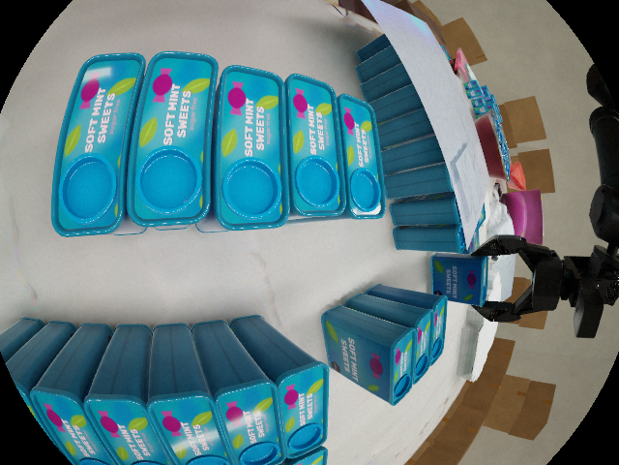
1. how far between pixel x=183, y=108 and pixel x=243, y=188
Answer in cm. Reply in plain English.
The straight-line distance between pixel x=183, y=108 and pixel x=243, y=188 is 4.7 centimeters.
2. Depth reading at pixel x=117, y=92 in cm? Reply in plain English.
The range from the camera to pixel x=117, y=92 is 6.1 centimeters.
3. I need to know if pixel x=183, y=108 is closer than 3.9 centimeters to the camera.
no
4. Can you estimate how far pixel x=246, y=85 is from pixel x=311, y=103 in cm? Reply in plain English.
Pixel x=311, y=103 and pixel x=246, y=85 are 4.0 centimeters apart.
5. What's the depth to pixel x=429, y=179 in cm? Reply in plain English.
Pixel x=429, y=179 is at a depth of 24.1 centimeters.
6. distance camera pixel x=311, y=103
Answer in cm. Reply in plain English.
Pixel x=311, y=103 lies at roughly 11.8 centimeters from the camera.
